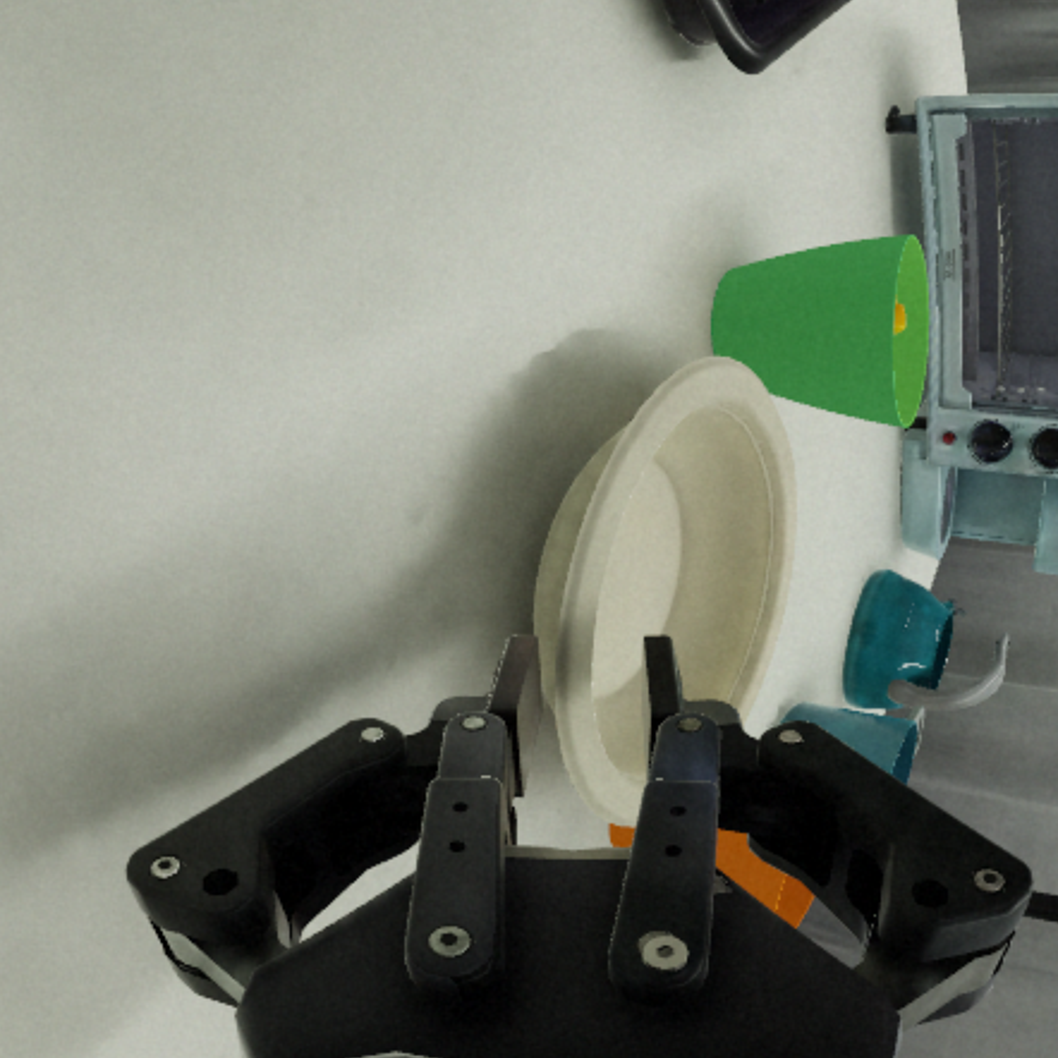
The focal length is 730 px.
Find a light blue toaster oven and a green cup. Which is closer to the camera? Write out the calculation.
Light blue toaster oven: pixel (1044, 283), depth: about 50.7 cm
Green cup: pixel (807, 309), depth: about 26.7 cm
Compare the depths: 26.7 < 50.7
Closer to the camera: green cup
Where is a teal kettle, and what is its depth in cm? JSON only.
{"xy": [896, 633], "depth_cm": 53.9}
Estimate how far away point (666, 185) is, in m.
0.263
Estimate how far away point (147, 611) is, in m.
0.118
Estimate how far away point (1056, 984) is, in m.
0.550
